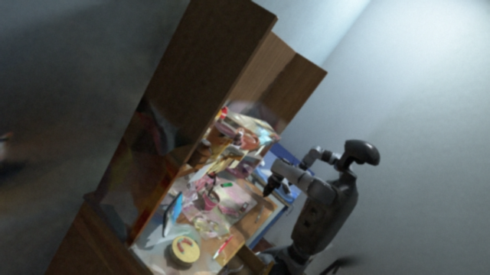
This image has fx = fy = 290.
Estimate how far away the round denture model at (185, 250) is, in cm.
87.0
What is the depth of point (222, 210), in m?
1.100
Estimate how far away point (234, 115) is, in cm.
113.3
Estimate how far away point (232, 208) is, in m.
1.170
